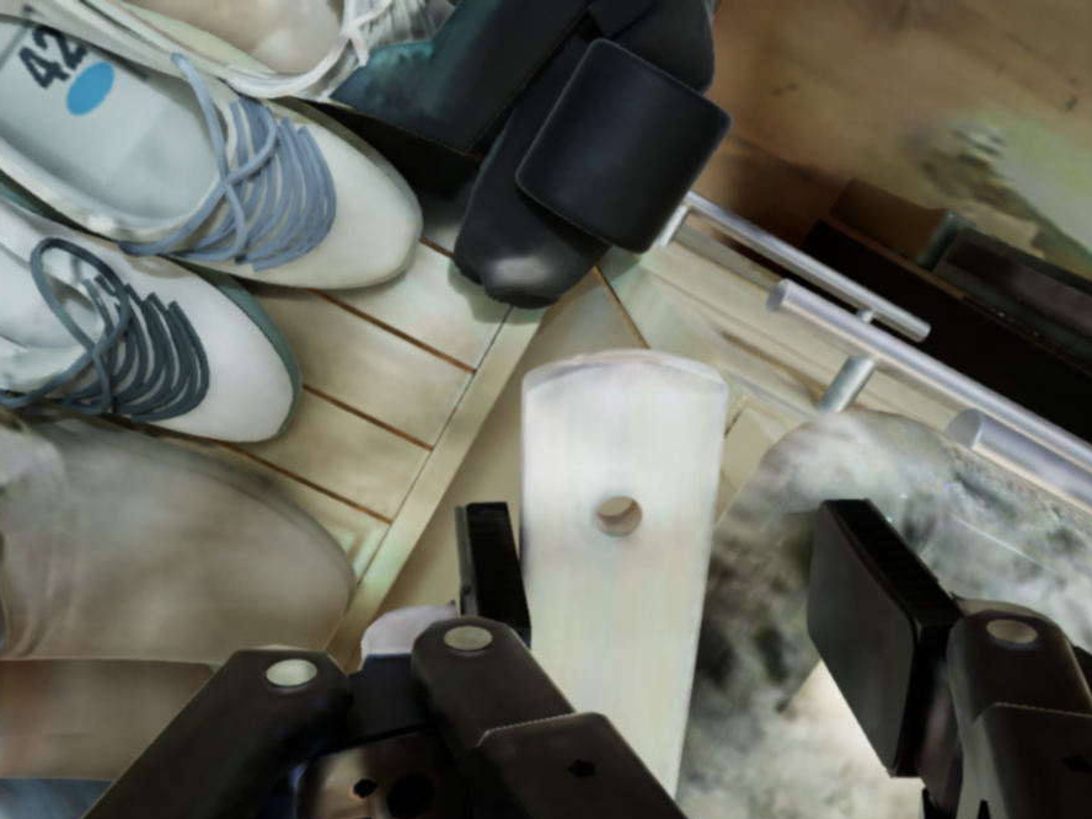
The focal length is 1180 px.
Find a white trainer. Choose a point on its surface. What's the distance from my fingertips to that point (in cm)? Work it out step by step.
Where the fingertips would meet: pixel (659, 557), depth ≈ 17.2 cm
White trainer: pixel (28, 110), depth ≈ 51.4 cm
Forward = object depth - fingertip depth = 51.4 - 17.2 = 34.2 cm
Right of the fingertips ≈ -21.8 cm
Down from the fingertips ≈ -17.0 cm
Distance = √(forward² + right² + down²) = √(34.2² + (-21.8)² + (-17.0)²) = 44.0 cm
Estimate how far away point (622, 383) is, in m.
0.15
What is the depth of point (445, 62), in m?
0.47
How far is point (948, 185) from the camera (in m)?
1.00
